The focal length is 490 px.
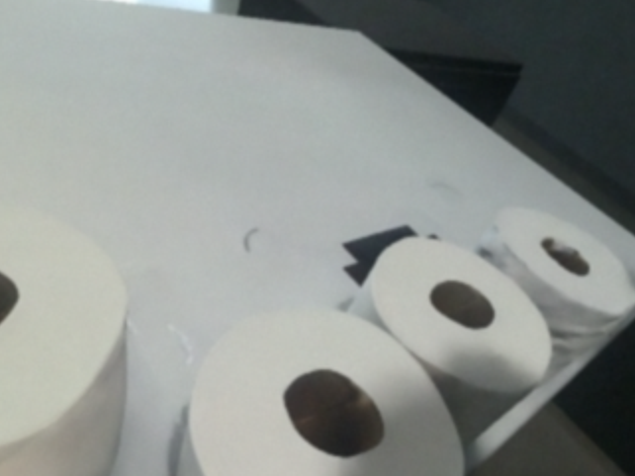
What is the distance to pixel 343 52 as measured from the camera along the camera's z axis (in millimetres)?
950

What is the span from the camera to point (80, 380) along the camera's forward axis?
18.6 cm

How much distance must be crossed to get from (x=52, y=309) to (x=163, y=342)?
5.20 inches

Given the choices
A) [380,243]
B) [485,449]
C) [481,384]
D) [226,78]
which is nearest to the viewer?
[481,384]

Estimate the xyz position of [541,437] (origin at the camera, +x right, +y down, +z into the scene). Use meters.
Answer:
(0.664, 0.590, 1.319)

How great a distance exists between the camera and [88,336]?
203mm

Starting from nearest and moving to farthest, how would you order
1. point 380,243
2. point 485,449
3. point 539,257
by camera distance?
1. point 485,449
2. point 539,257
3. point 380,243

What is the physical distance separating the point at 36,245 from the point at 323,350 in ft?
0.455

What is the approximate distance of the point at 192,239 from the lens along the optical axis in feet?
1.390

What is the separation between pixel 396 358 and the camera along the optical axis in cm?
24.1

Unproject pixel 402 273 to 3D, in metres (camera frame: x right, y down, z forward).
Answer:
(0.055, 0.023, 0.300)

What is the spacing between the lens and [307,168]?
0.577m

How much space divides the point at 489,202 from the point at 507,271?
1.073 ft

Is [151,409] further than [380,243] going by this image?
No

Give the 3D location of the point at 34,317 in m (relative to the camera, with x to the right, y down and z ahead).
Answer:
(-0.112, 0.033, 0.203)

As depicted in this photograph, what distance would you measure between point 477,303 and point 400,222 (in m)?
0.245

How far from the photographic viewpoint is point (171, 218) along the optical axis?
438 millimetres

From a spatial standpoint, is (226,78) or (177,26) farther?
(177,26)

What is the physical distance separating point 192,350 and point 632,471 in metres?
1.547

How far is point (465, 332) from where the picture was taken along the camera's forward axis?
27.3 centimetres

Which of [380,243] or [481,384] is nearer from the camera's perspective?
[481,384]

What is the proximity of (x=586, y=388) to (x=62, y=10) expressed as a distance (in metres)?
1.702

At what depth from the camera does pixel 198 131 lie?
56.6 centimetres
